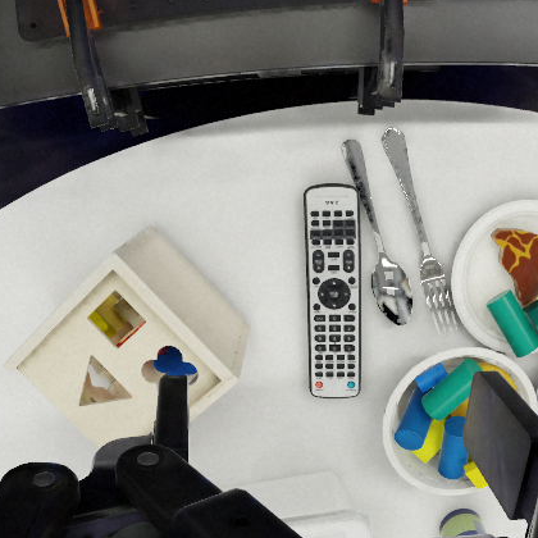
Taking its longest dimension, the black silver remote measures about 21 cm.
The nearer to the camera, of the black silver remote and the wooden shape sorter cube at <127, 270>, is the wooden shape sorter cube.
The width across the black silver remote works out to 5 cm.
